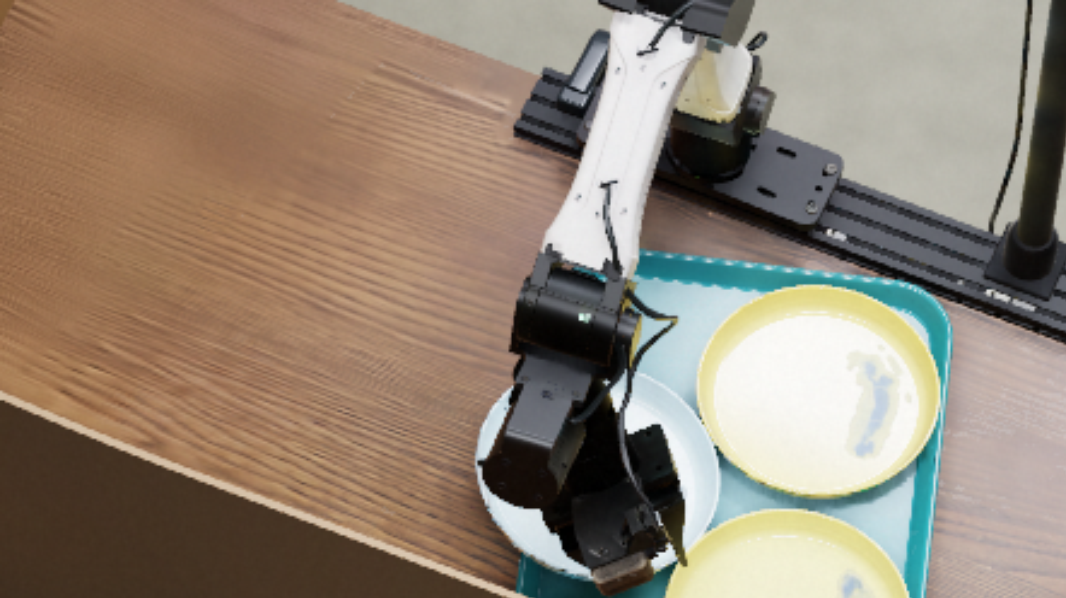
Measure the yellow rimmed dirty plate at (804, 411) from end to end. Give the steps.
Physical size ≈ 18.0 cm
Edge pixels: (735, 308), (899, 472)
Apparent size = √((899 - 735)² + (472 - 308)²) = 232 px
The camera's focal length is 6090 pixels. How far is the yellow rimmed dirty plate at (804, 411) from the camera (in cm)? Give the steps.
Depth = focal length · physical size / apparent size = 6090 · 18.0 / 232 = 472.5 cm
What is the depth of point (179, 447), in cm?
456.3
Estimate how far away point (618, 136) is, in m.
4.233
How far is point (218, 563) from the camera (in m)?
3.795
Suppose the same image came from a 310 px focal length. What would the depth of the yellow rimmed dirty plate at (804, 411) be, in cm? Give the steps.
Depth = focal length · physical size / apparent size = 310 · 18.0 / 232 = 24.1 cm
